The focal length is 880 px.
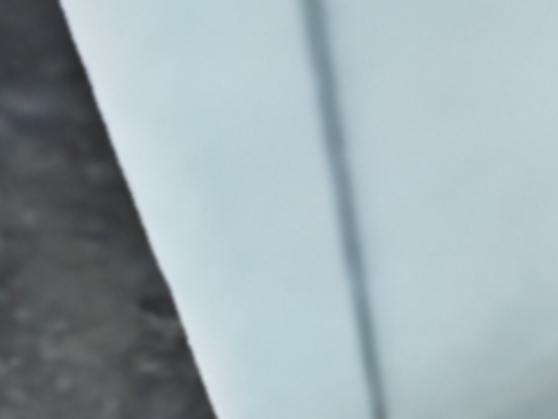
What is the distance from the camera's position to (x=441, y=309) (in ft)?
0.57

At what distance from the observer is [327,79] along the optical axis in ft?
0.43

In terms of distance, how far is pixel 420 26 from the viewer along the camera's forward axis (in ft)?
0.42

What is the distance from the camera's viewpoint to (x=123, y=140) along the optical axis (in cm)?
13.9

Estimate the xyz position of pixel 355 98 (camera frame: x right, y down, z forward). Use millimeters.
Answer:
(11, -17, 136)

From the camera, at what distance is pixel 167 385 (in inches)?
8.17

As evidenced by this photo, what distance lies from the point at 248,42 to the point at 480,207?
0.179 ft

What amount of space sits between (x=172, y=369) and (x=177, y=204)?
7.0 centimetres

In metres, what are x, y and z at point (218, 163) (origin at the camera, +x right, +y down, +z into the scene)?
(-0.010, -0.007, 0.138)

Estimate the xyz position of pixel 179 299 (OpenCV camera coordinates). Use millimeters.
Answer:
(-19, 17, 167)

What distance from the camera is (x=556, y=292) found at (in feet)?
0.57

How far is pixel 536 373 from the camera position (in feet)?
0.63

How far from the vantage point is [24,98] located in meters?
0.14

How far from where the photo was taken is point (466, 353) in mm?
184
